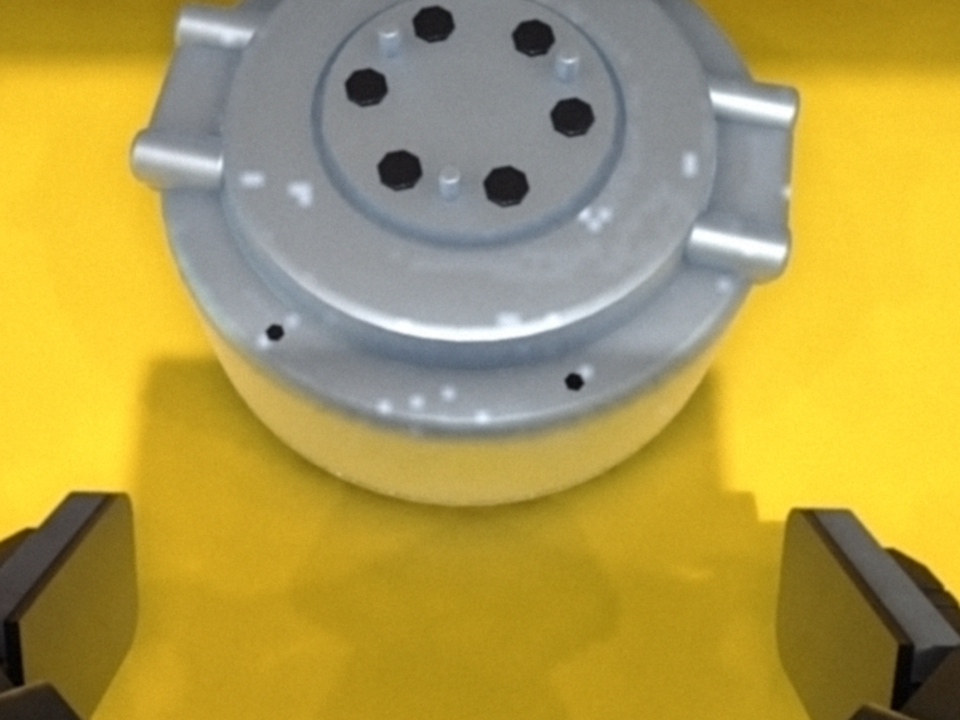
- Determine how far the end effector tips are from the grey metal cylinder at 532,154.
- 5.6 centimetres.
- In a straight line, how far is the spot at pixel 496,692 from the fingertips?
- 3.3 centimetres.
